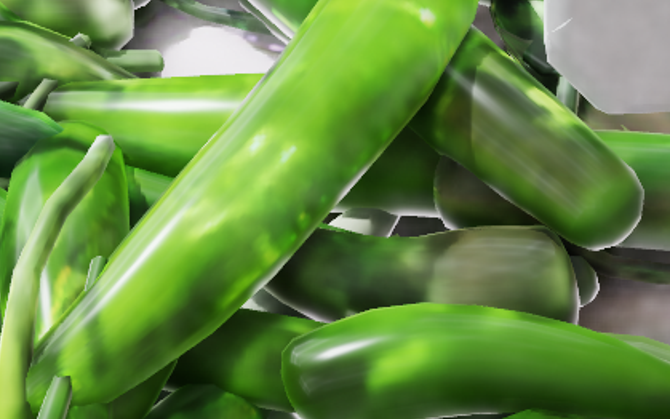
how far is the chili @ x=590, y=365 from point x=170, y=343 in real life
7.3 centimetres
how far is point x=168, y=291 from point x=239, y=26 in real life
11.4 centimetres
how far is point x=35, y=216 from point x=584, y=71 in real life
12.3 centimetres
